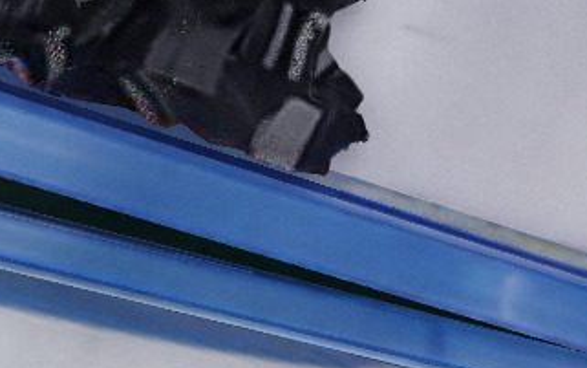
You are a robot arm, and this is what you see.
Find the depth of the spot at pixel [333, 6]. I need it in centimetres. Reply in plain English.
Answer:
The spot at pixel [333, 6] has a depth from the camera of 23.4 cm.
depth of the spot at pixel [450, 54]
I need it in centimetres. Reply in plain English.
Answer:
Along the camera's viewing axis, the spot at pixel [450, 54] is 25.2 cm out.
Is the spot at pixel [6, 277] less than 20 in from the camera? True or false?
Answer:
True
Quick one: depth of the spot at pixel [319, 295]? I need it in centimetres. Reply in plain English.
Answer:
The spot at pixel [319, 295] has a depth from the camera of 21.0 cm.
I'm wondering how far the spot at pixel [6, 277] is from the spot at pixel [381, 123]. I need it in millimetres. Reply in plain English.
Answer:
The spot at pixel [6, 277] lies at a distance from the spot at pixel [381, 123] of about 117 mm.
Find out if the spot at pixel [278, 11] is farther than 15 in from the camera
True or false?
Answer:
False
